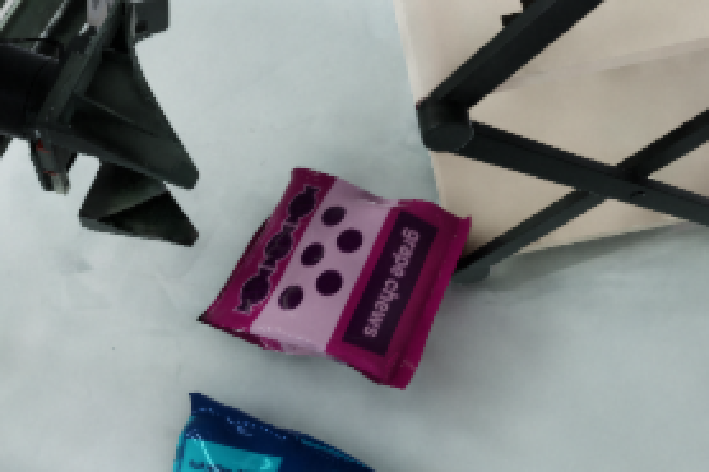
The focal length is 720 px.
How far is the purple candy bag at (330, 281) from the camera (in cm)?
51.7
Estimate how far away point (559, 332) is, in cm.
52.6
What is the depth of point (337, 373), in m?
0.530
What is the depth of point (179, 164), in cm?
42.3
